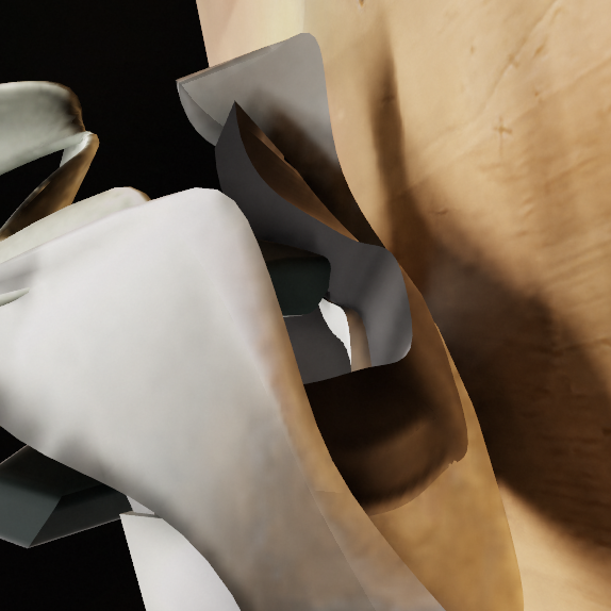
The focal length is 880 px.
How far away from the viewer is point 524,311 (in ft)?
0.827

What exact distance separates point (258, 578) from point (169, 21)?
2.005 feet

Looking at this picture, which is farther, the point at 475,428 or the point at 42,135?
the point at 475,428

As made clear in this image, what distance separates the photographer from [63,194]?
0.161 metres

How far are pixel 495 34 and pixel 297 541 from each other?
0.159 m

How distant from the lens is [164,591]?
0.164 metres

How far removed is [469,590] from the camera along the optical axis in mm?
194

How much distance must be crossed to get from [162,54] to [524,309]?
0.496 metres

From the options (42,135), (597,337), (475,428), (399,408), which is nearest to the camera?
(42,135)

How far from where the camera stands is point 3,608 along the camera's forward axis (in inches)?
23.35

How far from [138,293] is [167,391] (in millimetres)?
16

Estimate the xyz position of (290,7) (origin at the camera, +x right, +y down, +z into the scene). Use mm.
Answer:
(-7, -139, 416)

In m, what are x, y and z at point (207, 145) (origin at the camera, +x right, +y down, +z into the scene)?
(-0.073, -0.119, 0.663)

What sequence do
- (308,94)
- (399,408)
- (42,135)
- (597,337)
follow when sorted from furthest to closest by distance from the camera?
(308,94)
(597,337)
(399,408)
(42,135)

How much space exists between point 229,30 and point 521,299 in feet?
1.143

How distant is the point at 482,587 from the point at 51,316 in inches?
4.88

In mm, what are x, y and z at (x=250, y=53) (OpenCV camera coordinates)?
(-18, -85, 302)

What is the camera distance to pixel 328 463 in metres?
0.144

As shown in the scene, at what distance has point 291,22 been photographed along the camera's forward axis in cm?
41.9

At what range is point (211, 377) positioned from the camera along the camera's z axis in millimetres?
131

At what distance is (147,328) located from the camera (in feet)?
0.414

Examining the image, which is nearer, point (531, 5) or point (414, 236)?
point (531, 5)
